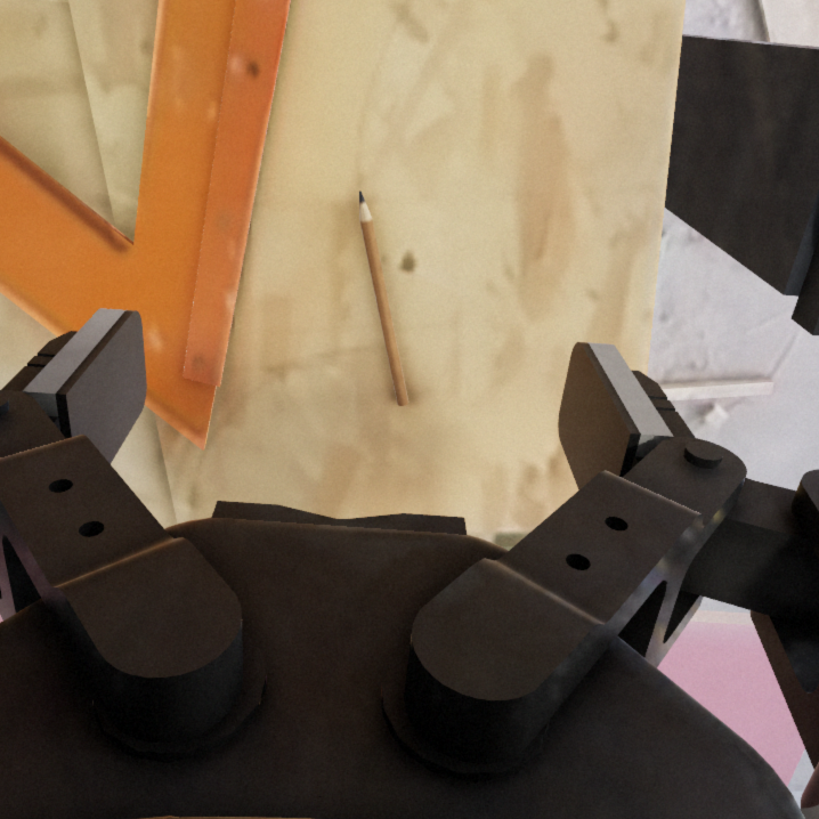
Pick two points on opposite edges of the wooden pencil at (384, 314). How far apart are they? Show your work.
Physical size ≈ 13.4 cm
Opposite edges: (360, 190), (403, 406)
Size in pixels = √((403 − 360)² + (406 − 190)²) = 220 px
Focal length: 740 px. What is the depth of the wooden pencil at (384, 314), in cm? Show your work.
Distance from the camera = focal length × physical size / size in pixels = 740 × 13.4 / 220 = 45.1 cm
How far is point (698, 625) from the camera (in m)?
0.550
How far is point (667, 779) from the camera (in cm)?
6.2
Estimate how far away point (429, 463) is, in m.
0.489
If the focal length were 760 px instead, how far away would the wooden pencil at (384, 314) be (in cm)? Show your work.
Distance from the camera = focal length × physical size / size in pixels = 760 × 13.4 / 220 = 46.3 cm
